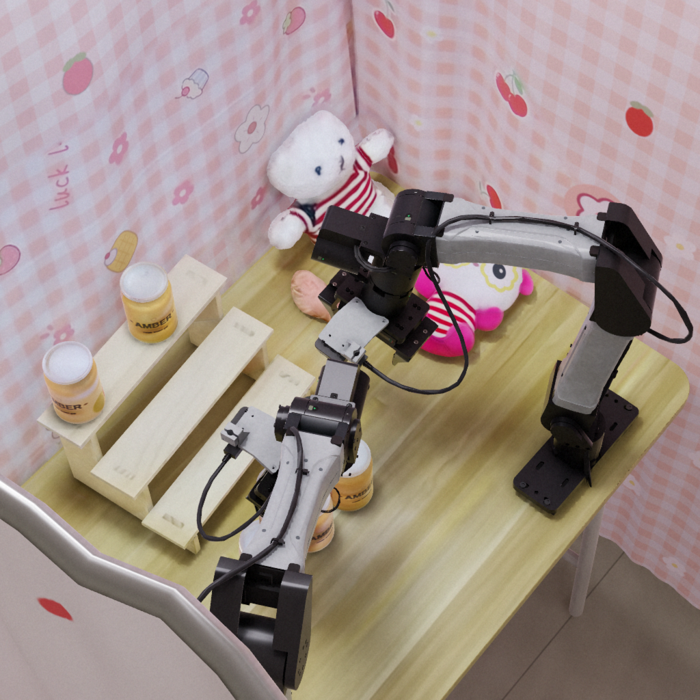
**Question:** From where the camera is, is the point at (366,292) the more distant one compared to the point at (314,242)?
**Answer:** no

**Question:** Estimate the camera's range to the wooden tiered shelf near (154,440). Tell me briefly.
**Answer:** 6.4 feet, roughly.

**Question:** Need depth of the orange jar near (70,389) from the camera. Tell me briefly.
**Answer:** Its depth is about 6.0 feet.

